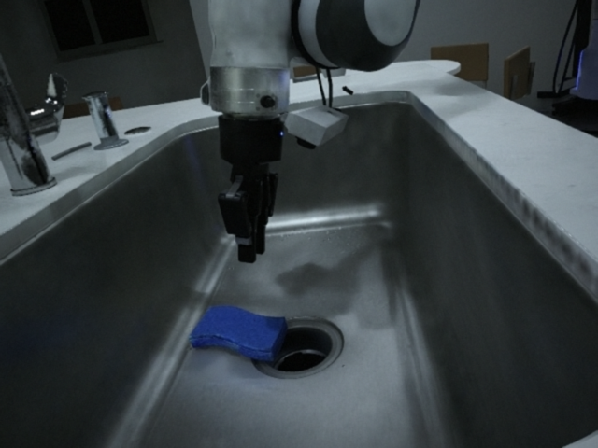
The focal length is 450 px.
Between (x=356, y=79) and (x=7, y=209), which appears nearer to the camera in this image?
(x=7, y=209)

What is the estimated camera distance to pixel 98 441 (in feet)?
1.447

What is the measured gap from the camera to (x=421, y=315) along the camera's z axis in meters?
0.564

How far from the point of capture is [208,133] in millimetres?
841

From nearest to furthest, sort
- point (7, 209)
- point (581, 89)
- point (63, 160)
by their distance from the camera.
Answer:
point (7, 209) < point (63, 160) < point (581, 89)

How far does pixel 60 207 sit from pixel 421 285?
1.485 ft

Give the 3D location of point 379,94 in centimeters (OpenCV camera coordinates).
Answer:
(14.3, -22.9, 79.4)

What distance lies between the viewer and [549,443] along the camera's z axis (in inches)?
10.33

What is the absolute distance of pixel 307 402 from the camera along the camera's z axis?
48.0 cm

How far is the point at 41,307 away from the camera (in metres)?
0.409

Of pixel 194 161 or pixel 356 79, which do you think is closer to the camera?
pixel 194 161

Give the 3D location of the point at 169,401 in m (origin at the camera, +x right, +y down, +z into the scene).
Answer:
(-0.145, 0.199, 0.503)

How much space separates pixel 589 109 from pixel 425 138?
56.5 cm

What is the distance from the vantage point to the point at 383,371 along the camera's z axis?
0.498 meters

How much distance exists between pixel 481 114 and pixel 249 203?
0.931 ft

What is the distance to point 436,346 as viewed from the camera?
50.4 cm

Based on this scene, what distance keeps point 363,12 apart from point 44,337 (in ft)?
1.361
